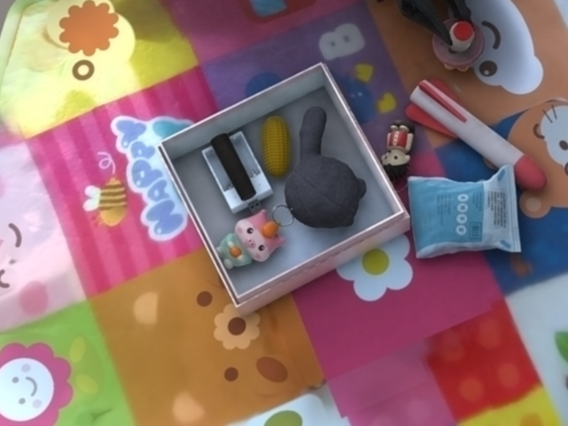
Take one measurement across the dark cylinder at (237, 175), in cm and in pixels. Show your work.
True span ≈ 7.7 cm
Edges: (217, 135), (249, 198)
Apparent span = √((249 - 217)² + (198 - 135)²) = 71 px
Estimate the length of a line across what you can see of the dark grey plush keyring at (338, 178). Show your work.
True span ≈ 8.0 cm
Edges: (296, 165), (366, 188)
Apparent span = √((366 - 296)² + (188 - 165)²) = 74 px
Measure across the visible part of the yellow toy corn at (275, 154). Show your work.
True span ≈ 6.7 cm
Edges: (275, 116), (275, 178)
Apparent span = 178 - 116 = 62 px
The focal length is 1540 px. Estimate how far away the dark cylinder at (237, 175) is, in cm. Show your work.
Depth = focal length × true span / apparent span = 1540 × 7.7 / 71 = 167.0 cm
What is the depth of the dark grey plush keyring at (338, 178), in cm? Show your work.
Depth = focal length × true span / apparent span = 1540 × 8.0 / 74 = 166.5 cm
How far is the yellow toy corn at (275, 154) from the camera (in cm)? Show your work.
Depth = focal length × true span / apparent span = 1540 × 6.7 / 62 = 166.4 cm
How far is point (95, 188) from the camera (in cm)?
167.5
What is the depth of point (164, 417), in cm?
157.9
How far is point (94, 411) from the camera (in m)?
1.577
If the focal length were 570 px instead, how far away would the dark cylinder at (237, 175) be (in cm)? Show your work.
Depth = focal length × true span / apparent span = 570 × 7.7 / 71 = 61.8 cm
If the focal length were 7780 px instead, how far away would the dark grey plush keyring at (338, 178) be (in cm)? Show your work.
Depth = focal length × true span / apparent span = 7780 × 8.0 / 74 = 841.1 cm
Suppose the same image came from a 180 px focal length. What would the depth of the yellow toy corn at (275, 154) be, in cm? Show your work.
Depth = focal length × true span / apparent span = 180 × 6.7 / 62 = 19.5 cm
